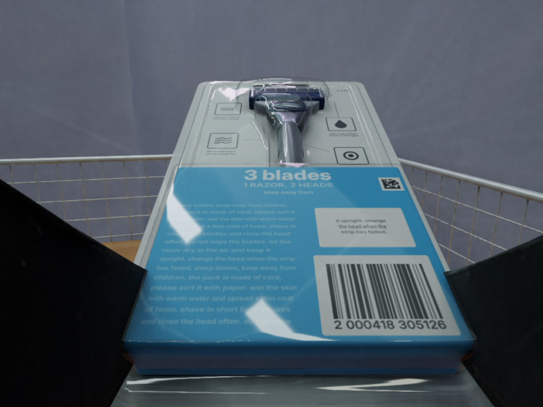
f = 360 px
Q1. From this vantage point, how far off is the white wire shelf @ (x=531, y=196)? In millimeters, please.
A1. 170 millimeters

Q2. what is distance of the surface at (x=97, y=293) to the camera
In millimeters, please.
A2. 67 millimeters

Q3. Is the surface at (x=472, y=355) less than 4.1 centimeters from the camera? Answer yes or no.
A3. no

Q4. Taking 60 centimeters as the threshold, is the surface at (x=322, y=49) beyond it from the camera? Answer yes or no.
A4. no

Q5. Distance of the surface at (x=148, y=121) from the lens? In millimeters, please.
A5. 681 millimeters

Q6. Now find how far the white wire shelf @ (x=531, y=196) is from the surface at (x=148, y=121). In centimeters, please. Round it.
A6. 64 centimeters

